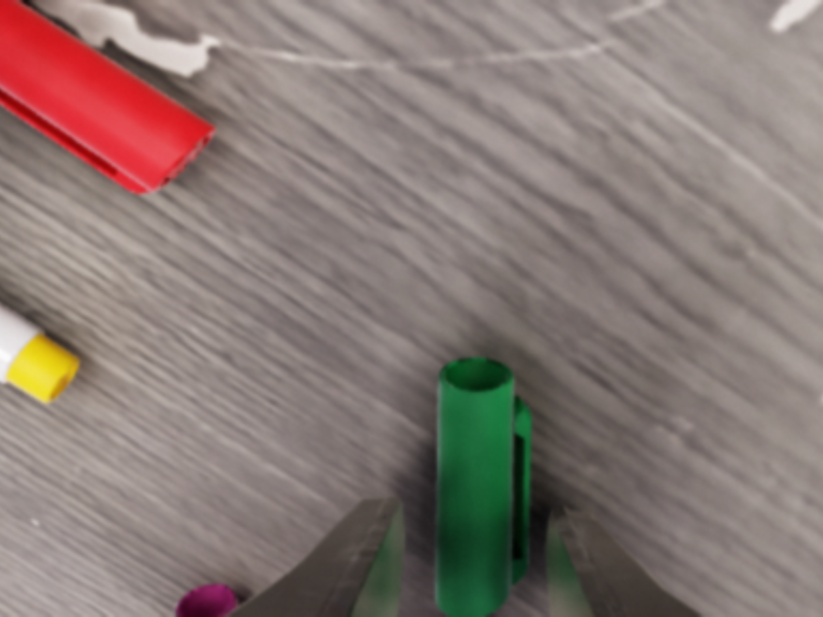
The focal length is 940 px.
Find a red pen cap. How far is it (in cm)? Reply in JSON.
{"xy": [116, 142], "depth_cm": 12.3}
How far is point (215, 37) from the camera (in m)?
0.127
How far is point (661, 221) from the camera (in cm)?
12.6
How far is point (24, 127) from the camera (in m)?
0.139
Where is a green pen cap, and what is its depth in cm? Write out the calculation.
Pixel: (479, 575)
Edges: (437, 486), (529, 488)
Apparent span = √((529 − 437)² + (488 − 486)²) = 92 px
True span ≈ 1.4 cm
Distance from the camera = focal length × true span / apparent span = 940 × 1.4 / 92 = 14.3 cm
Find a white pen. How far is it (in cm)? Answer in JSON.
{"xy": [52, 369], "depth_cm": 14.7}
